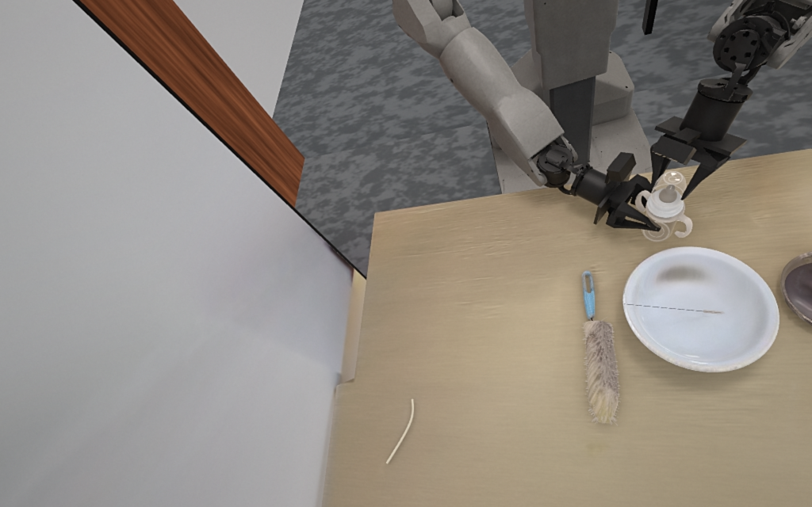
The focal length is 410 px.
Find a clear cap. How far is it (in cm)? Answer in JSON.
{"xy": [672, 185], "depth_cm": 62.7}
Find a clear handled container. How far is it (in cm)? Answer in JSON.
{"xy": [672, 221], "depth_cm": 67.9}
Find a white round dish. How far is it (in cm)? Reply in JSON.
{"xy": [722, 337], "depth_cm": 64.6}
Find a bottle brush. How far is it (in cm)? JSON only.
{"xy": [598, 397], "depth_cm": 64.2}
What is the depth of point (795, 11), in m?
0.526
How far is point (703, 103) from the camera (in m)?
0.556
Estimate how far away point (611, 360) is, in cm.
66.3
